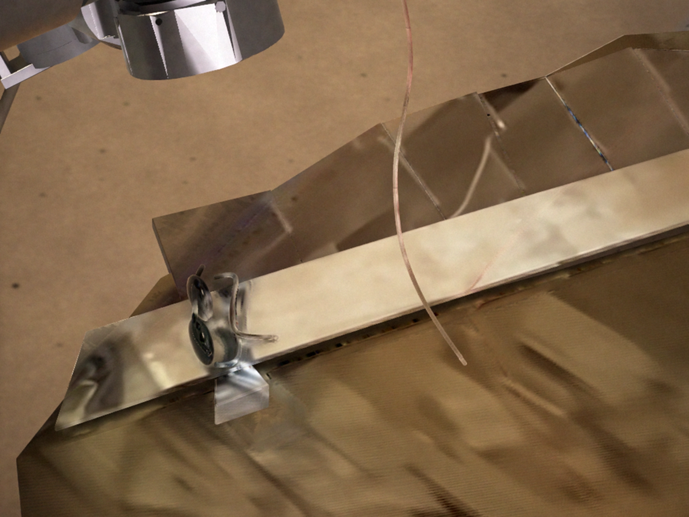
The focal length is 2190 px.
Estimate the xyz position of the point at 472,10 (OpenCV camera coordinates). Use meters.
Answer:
(0.181, -0.350, 3.089)

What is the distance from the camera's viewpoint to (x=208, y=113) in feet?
9.490

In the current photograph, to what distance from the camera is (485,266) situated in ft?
6.673

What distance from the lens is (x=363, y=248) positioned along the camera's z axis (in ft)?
6.743

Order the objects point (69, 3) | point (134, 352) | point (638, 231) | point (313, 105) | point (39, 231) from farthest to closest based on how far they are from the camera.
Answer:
point (313, 105)
point (39, 231)
point (638, 231)
point (134, 352)
point (69, 3)

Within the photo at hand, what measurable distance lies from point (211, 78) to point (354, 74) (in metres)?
0.194

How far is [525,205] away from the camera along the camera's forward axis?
210.7 cm

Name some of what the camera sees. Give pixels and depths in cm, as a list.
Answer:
- pinkish wire [410,44]: 185.6 cm

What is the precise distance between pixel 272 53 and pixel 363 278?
102.6cm

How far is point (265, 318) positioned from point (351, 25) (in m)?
1.141

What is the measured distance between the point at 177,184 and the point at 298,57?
313 millimetres

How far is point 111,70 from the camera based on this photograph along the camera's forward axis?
295.4 cm

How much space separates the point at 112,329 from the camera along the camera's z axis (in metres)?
1.964

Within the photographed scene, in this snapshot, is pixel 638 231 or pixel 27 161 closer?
pixel 638 231

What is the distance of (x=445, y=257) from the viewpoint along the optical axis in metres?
2.045

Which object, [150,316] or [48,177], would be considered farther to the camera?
[48,177]

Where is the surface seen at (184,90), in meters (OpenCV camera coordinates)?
(-0.214, -0.225, 2.927)

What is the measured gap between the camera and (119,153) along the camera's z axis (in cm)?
282.3
